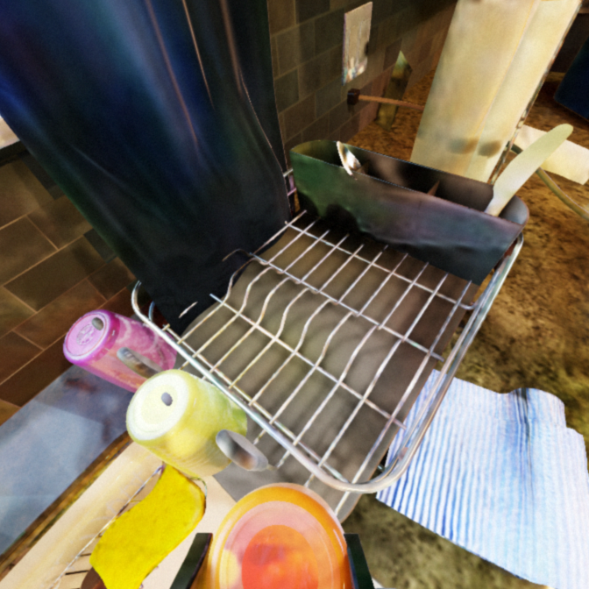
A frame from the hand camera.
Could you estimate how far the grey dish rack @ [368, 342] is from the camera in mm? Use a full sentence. The camera sees the grey dish rack @ [368, 342] at a depth of 364 mm.
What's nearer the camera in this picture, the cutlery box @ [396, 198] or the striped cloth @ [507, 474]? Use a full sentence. Of the striped cloth @ [507, 474] and the cutlery box @ [396, 198], the one nearer the lens is the striped cloth.
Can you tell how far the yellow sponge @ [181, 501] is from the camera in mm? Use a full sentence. The camera is separated from the yellow sponge @ [181, 501] by 344 mm.
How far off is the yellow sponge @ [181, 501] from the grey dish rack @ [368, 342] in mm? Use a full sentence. The distance from the grey dish rack @ [368, 342] to the yellow sponge @ [181, 501] is 290 mm.
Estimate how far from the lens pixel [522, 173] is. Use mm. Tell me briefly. Pixel [522, 173] lies at roughly 310 mm from the camera.
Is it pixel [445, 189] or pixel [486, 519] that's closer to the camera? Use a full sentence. In this photo, of pixel [445, 189] and pixel [486, 519], the one closer to the camera is pixel [486, 519].
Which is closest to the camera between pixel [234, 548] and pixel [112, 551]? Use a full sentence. Comparing how far pixel [234, 548] and pixel [112, 551] are from the camera, the nearer is pixel [234, 548].
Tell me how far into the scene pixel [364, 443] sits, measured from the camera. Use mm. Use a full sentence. In this image, the depth of pixel [364, 443] is roughly 297 mm.
